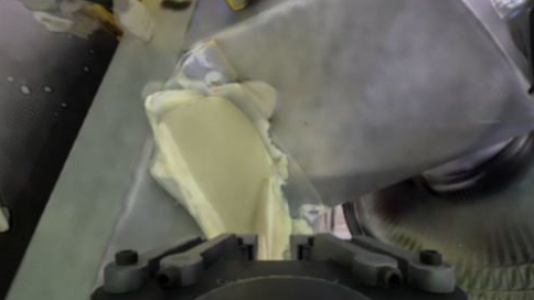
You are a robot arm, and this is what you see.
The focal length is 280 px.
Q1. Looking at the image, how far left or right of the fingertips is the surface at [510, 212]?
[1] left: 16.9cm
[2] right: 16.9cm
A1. 2

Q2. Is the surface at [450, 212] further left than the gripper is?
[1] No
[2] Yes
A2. 1

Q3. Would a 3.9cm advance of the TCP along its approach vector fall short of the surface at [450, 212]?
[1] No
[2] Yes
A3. 2

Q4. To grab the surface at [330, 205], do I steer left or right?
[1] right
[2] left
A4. 1

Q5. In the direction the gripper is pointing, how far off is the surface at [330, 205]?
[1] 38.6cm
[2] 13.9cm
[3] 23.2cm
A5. 2

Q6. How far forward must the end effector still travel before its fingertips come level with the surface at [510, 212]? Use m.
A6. 0.015m.

